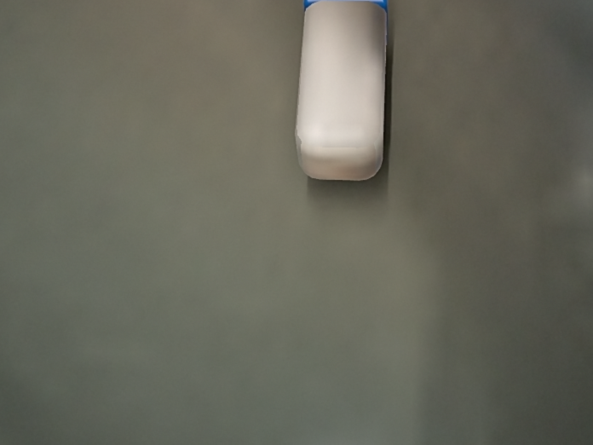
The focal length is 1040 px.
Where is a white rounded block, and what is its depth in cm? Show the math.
Location: (333, 74)
Opposite edges: (299, 70), (384, 73)
Size in the image = √((384 − 299)² + (73 − 70)²) = 85 px
True size ≈ 1.9 cm
Depth = focal length × true size / size in the image = 1040 × 1.9 / 85 = 23.2 cm
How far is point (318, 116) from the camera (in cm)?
22.3
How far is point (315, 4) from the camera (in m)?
0.240
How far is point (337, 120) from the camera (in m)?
0.222
